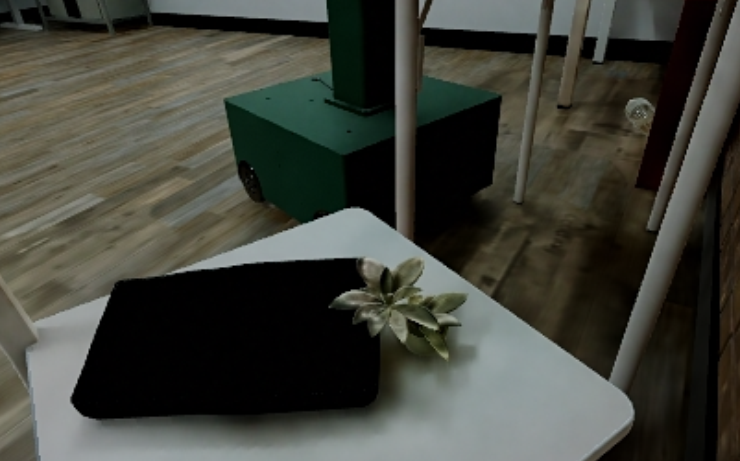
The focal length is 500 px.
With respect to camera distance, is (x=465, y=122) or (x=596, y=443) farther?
(x=465, y=122)

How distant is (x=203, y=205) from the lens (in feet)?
5.115

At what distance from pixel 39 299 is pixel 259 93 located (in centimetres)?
79.8

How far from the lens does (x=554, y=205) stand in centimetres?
147.9

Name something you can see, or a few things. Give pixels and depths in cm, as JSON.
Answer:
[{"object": "small green plant", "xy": [370, 303], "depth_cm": 41.1}, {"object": "black flat pouch", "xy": [272, 345], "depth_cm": 40.8}]

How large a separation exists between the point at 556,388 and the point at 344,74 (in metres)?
1.035

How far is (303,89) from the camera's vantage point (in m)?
1.464

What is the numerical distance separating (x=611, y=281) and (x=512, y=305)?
0.257m

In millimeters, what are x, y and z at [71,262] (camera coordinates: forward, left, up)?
(1316, 813, -87)

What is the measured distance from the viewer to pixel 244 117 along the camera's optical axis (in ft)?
4.435

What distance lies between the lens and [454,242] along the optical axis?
1335 millimetres

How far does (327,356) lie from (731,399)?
2.047 ft

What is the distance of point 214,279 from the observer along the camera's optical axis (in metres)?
0.485

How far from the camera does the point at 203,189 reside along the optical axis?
65.23 inches

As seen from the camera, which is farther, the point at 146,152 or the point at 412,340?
the point at 146,152

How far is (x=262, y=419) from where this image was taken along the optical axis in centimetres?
38.0

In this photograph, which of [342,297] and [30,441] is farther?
[30,441]

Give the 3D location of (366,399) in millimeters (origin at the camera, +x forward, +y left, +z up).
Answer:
(374, 3, -127)
